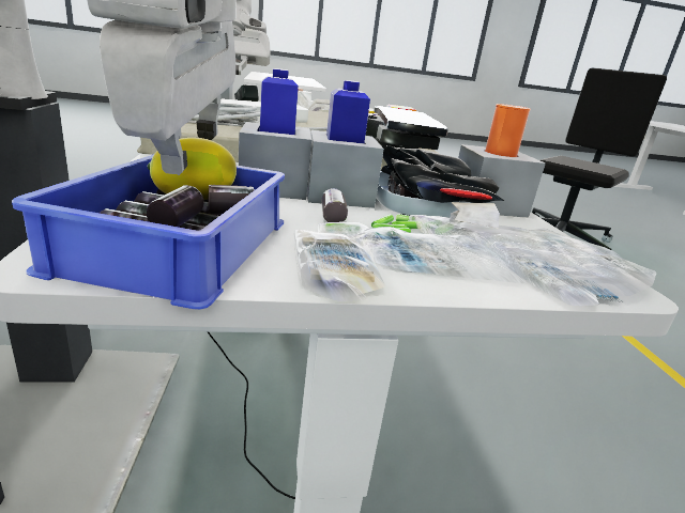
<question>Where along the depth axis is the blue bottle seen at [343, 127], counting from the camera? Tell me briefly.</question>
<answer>It's roughly 56.3 centimetres from the lens.</answer>
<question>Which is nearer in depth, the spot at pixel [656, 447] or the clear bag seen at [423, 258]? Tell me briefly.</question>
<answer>The clear bag seen at [423, 258], it seems.</answer>
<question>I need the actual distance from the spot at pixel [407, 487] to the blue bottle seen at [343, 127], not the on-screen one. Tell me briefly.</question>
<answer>About 91.3 centimetres.</answer>
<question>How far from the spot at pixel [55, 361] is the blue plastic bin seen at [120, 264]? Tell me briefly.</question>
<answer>I get 113.4 centimetres.</answer>
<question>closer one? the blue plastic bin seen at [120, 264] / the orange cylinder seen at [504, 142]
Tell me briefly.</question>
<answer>The blue plastic bin is the nearer one.</answer>
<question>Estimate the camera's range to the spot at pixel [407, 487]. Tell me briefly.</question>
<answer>Approximately 108.2 centimetres.</answer>
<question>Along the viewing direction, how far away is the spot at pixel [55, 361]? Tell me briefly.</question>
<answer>It's about 121.5 centimetres away.</answer>
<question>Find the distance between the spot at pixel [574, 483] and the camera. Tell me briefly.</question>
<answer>115.3 centimetres, roughly.</answer>
